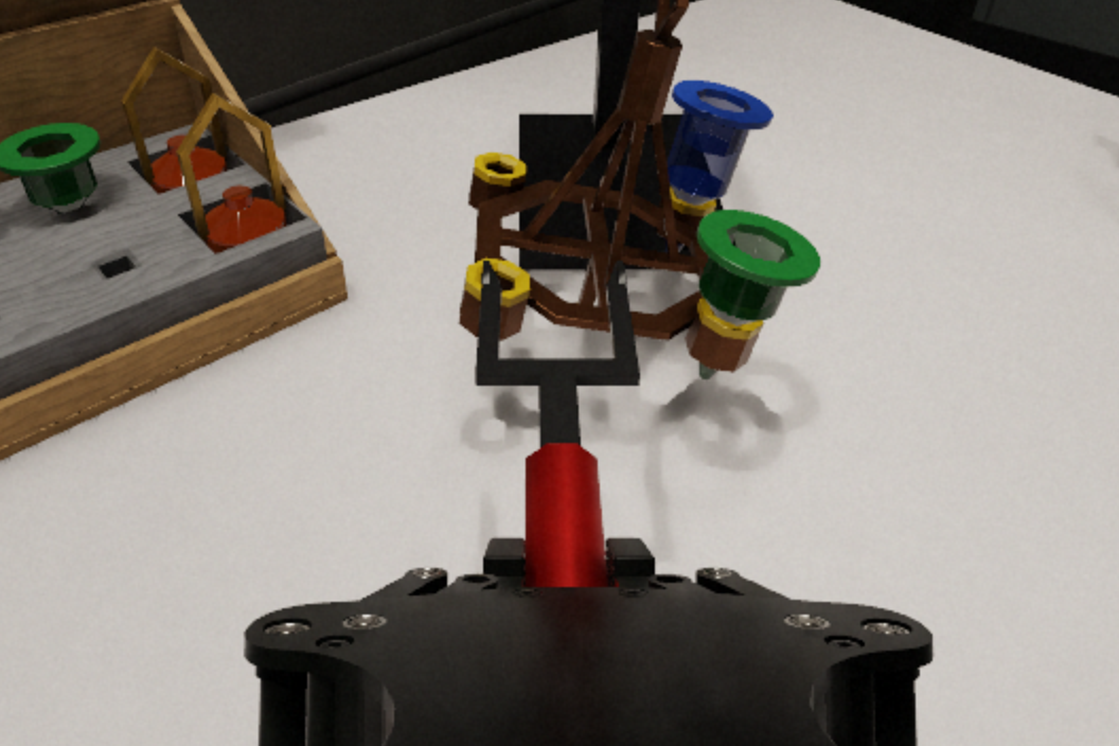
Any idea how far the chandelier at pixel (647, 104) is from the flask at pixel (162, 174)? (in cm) 25.4 centimeters
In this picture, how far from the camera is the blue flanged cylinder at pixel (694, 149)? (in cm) 36.8 centimeters
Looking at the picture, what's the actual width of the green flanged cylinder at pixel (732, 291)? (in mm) 40 millimeters
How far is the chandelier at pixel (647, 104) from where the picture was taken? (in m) 0.312 meters
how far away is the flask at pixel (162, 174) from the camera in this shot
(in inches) 16.8 inches
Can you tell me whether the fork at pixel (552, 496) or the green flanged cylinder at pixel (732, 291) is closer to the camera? The fork
